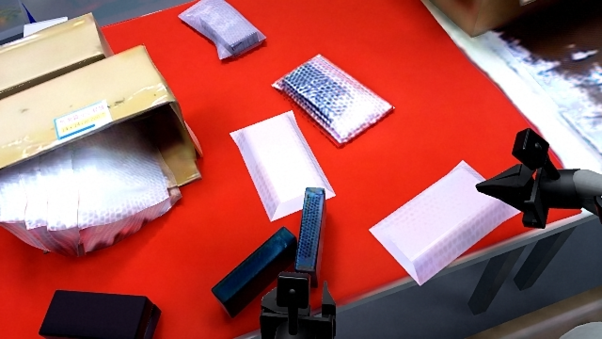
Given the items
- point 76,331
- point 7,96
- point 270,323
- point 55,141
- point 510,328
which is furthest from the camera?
point 510,328

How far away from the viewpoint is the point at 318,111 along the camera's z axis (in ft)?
3.34

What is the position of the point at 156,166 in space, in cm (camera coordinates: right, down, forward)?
(-28.3, -0.6, 96.7)

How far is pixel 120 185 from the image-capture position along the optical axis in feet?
2.84

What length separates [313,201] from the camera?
831mm

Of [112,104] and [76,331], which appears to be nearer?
[76,331]

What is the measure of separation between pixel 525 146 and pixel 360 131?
0.39 metres

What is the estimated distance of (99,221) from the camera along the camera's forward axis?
0.82 m

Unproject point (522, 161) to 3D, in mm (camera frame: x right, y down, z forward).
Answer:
(298, -11, 663)

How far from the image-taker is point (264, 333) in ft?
2.31

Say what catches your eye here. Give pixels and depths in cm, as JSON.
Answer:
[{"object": "dark rectangular block", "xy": [241, 292], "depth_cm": 76.4}, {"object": "open tan cardboard box", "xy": [57, 112], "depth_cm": 86.4}, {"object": "bubble wrap bag", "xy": [284, 171], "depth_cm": 90.4}]

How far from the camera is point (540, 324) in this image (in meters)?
1.21

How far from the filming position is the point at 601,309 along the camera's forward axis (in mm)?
1217

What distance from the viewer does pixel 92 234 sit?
33.15 inches

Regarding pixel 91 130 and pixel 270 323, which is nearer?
pixel 270 323

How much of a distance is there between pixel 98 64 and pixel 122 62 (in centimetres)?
4.7

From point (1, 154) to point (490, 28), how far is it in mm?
1025

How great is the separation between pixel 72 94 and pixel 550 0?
3.421 feet
